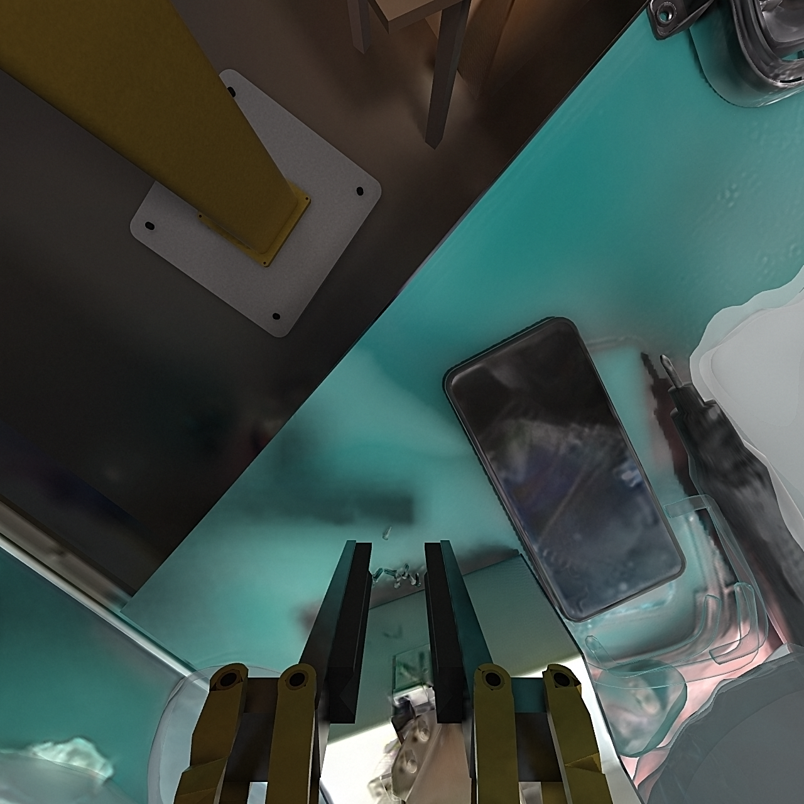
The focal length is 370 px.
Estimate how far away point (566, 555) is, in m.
0.215
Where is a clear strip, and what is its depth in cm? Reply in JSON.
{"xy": [752, 632], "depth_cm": 21.4}
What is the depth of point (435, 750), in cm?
14.7
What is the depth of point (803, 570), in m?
0.194
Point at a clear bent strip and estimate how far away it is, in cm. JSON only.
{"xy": [734, 556], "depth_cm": 20.8}
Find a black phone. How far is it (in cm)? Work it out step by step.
Pixel: (561, 504)
Opposite edges: (503, 343), (631, 599)
Span in pixels = √((631 − 503)² + (599 − 343)²) = 286 px
True span ≈ 17.1 cm
Depth = focal length × true span ÷ span in pixels = 370 × 17.1 ÷ 286 = 22.1 cm
